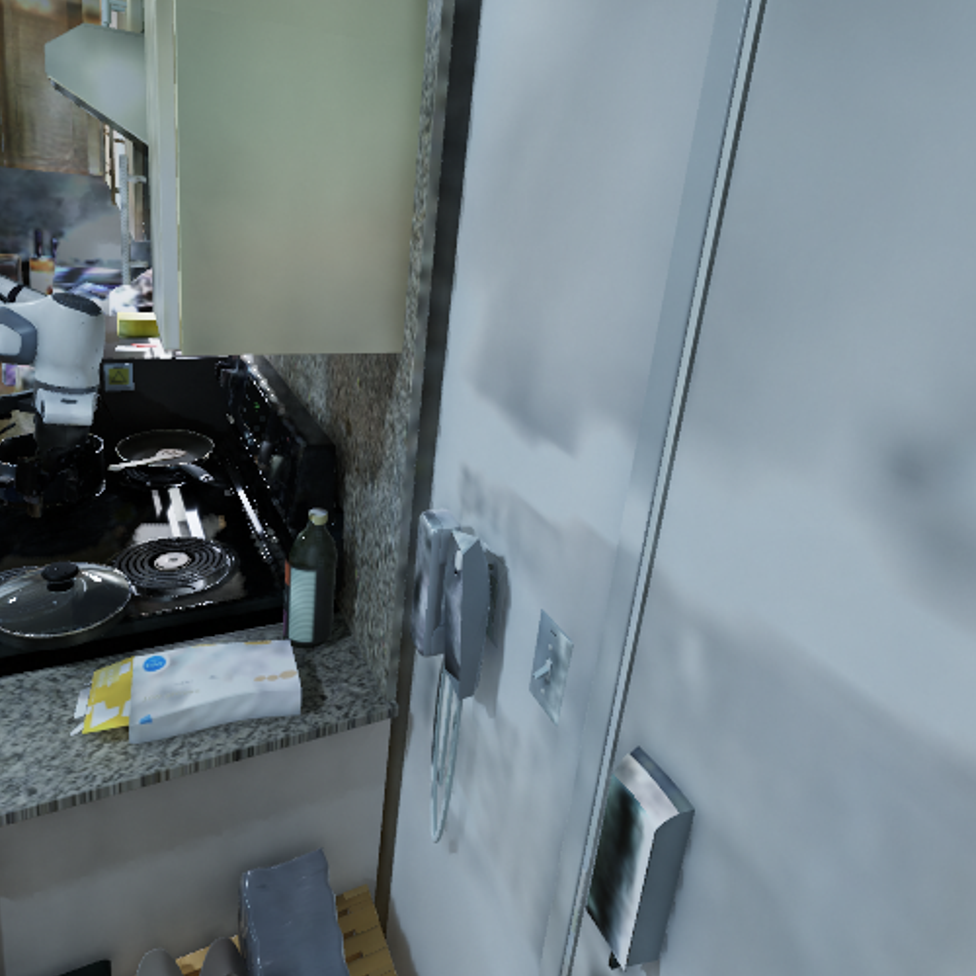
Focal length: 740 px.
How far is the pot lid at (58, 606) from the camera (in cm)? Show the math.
Actual size ≈ 13.7 cm
Edge pixels: (58, 562), (58, 648)
Apparent size = 648 - 562 = 86 px
Depth = focal length × actual size / apparent size = 740 × 13.7 / 86 = 117.9 cm
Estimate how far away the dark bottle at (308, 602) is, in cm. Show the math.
Actual size ≈ 22.9 cm
Edge pixels: (307, 648), (312, 523)
Apparent size = √((312 - 307)² + (648 - 523)²) = 125 px
Depth = focal length × actual size / apparent size = 740 × 22.9 / 125 = 135.6 cm
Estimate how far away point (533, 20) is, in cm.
83.6
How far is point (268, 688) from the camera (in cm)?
112.7
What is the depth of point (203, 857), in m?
1.139
